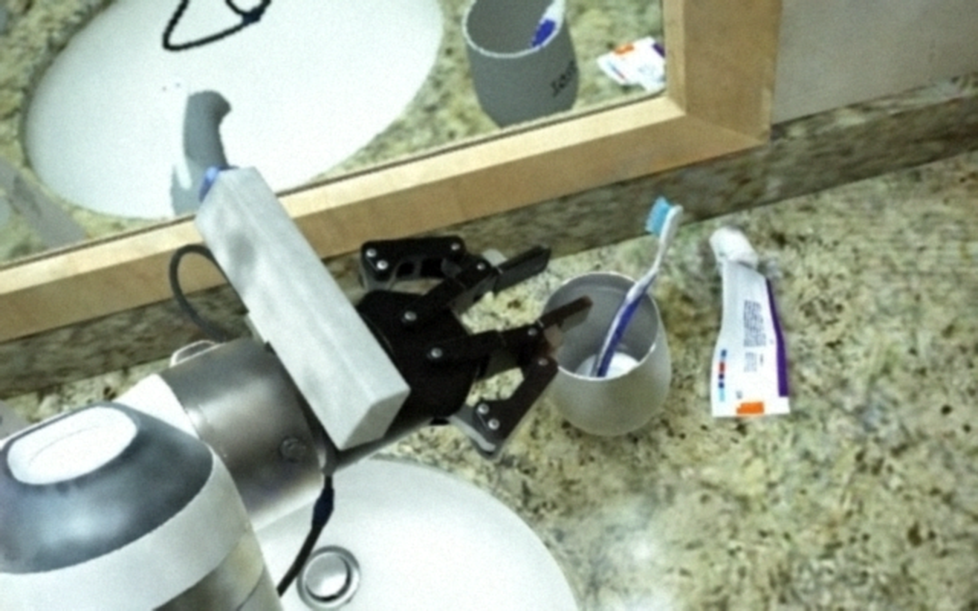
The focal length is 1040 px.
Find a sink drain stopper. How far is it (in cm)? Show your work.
Pixel: (326, 584)
Endpoints: (326, 554), (326, 597)
Apparent size = 597 − 554 = 43 px
Actual size ≈ 3.6 cm
Distance from the camera = focal length × actual size ÷ apparent size = 1040 × 3.6 ÷ 43 = 87.1 cm
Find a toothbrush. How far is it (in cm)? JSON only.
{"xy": [668, 223], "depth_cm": 61.0}
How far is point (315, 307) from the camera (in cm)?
43.4
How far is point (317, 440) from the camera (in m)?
0.49
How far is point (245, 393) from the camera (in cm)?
46.8
